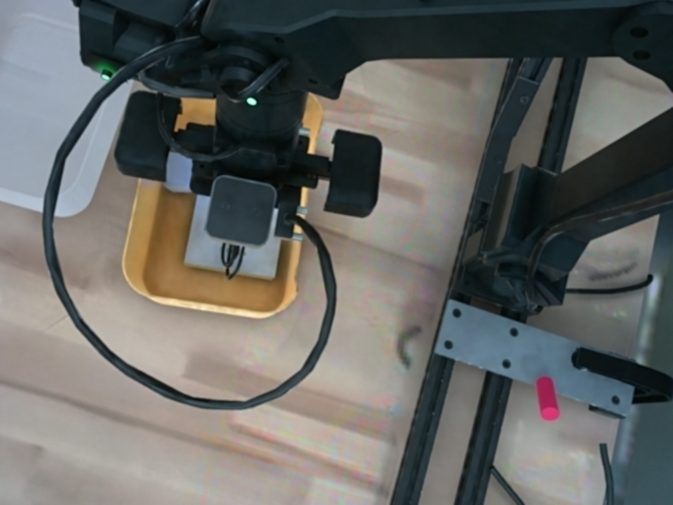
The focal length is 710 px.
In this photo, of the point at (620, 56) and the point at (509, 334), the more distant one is the point at (509, 334).
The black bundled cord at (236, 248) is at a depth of 23 inches.
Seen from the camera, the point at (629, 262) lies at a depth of 27 inches.
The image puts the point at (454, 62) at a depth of 28 inches.
